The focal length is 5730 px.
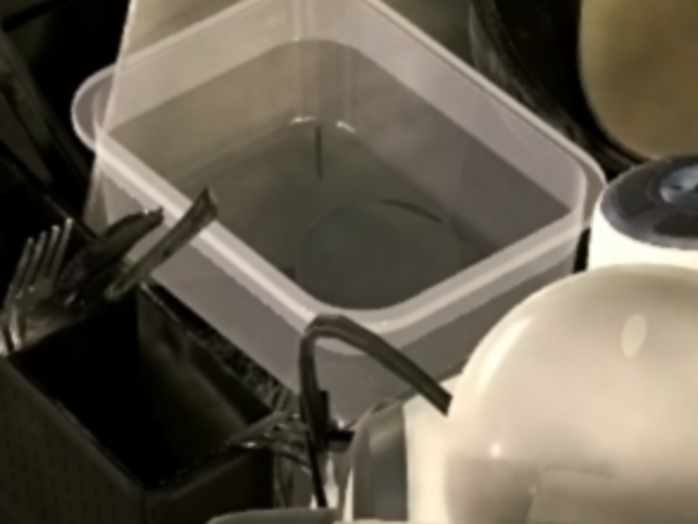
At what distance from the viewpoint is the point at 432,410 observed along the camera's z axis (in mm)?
1596

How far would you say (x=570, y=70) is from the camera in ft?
7.292

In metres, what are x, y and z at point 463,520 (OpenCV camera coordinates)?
(0.029, 0.066, 1.457)

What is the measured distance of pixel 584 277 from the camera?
145.8cm

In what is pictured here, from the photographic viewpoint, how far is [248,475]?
2060 mm

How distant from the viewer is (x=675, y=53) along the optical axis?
223.2 centimetres

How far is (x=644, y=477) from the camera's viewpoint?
1.424 metres

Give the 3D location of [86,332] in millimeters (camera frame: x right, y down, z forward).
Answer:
(-96, 26, 2097)

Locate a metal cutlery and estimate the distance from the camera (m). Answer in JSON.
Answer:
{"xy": [198, 222], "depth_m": 2.038}

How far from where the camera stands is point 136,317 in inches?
83.12

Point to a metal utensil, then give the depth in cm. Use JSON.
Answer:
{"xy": [96, 253], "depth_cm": 202.6}

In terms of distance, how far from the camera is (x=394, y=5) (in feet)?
7.293
